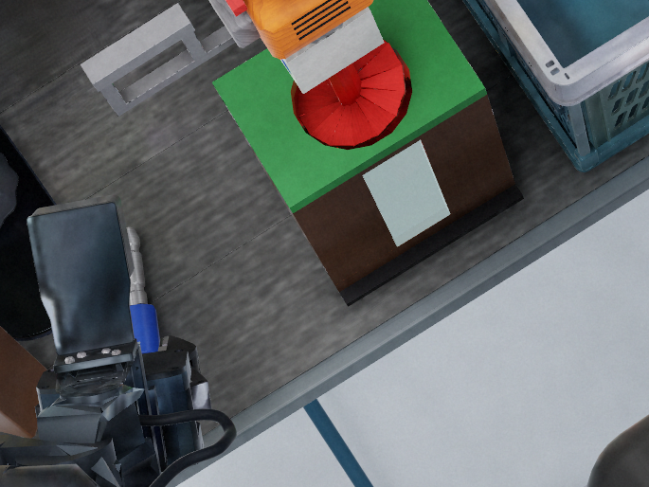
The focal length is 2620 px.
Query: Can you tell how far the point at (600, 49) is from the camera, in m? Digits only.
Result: 1.4
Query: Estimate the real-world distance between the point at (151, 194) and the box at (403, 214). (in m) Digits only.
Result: 0.2
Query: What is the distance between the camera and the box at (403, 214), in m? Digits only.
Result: 1.5
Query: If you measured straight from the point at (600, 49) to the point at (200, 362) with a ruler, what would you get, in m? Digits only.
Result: 0.3
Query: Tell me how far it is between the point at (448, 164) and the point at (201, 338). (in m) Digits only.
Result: 0.2
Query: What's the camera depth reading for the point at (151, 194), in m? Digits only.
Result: 1.6
